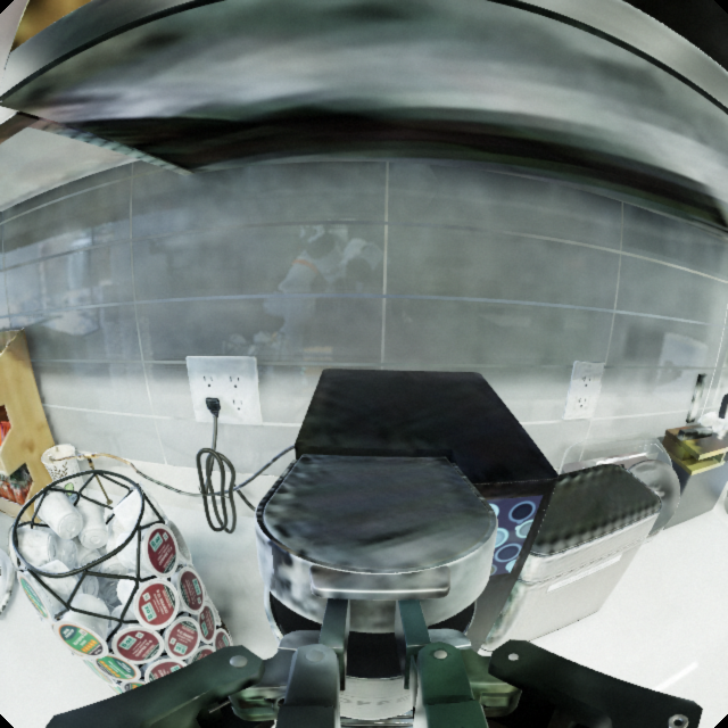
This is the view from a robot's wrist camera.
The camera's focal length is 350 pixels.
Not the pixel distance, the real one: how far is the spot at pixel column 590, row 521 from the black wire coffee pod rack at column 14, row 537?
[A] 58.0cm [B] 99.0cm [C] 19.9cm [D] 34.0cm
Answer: [A]
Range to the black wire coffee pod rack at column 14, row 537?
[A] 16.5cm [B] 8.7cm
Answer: [A]
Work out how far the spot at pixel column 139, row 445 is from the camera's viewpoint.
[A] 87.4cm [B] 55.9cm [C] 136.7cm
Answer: [B]
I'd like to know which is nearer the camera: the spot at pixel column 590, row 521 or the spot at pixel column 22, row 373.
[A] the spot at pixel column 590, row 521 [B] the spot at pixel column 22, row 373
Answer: [A]
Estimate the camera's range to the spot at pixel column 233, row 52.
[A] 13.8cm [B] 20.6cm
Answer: [A]
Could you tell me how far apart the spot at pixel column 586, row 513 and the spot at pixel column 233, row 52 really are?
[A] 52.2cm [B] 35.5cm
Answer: [A]
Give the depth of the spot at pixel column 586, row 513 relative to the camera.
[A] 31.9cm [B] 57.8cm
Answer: [A]
